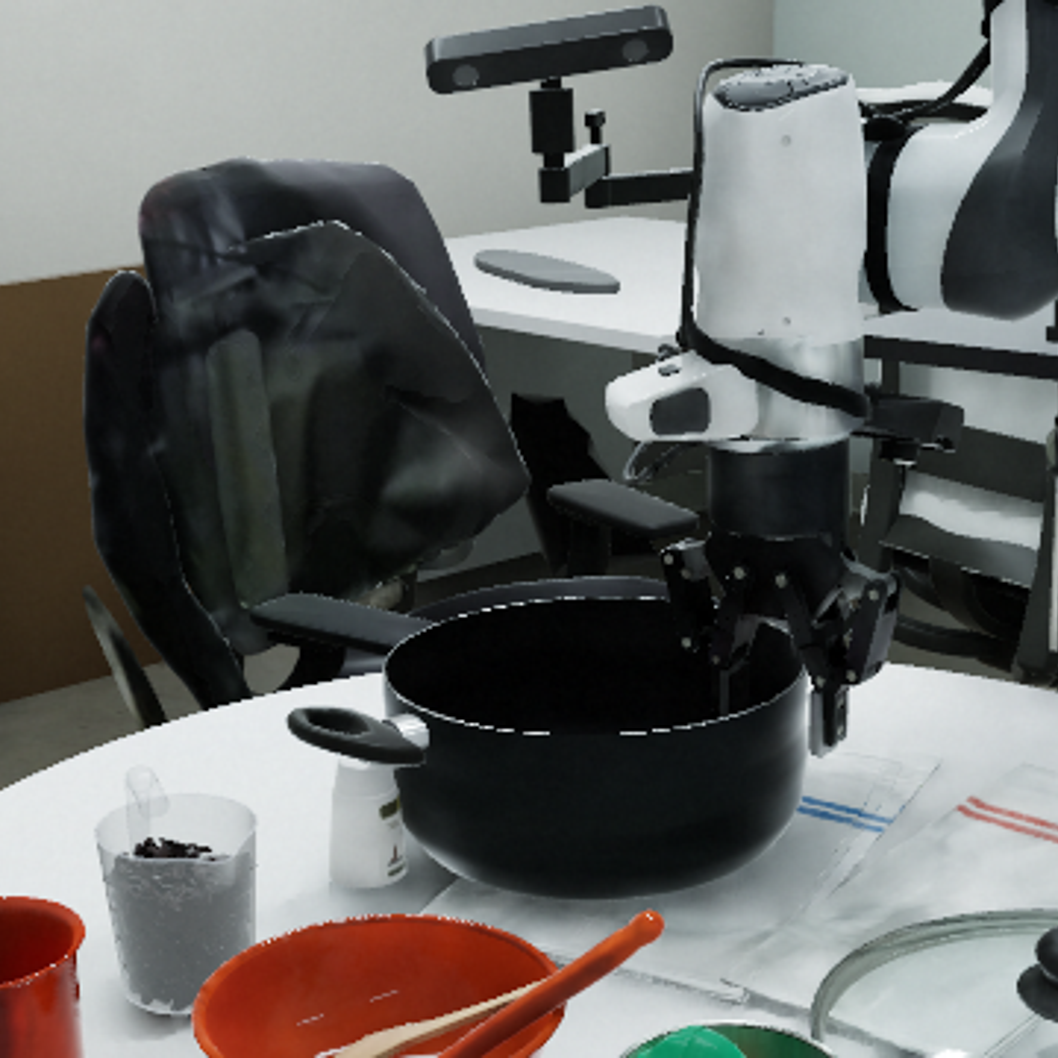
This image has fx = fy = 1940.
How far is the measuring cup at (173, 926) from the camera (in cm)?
99.6
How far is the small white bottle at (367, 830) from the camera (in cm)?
112.3
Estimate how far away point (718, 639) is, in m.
1.042
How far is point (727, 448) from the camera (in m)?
0.977
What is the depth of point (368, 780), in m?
1.065
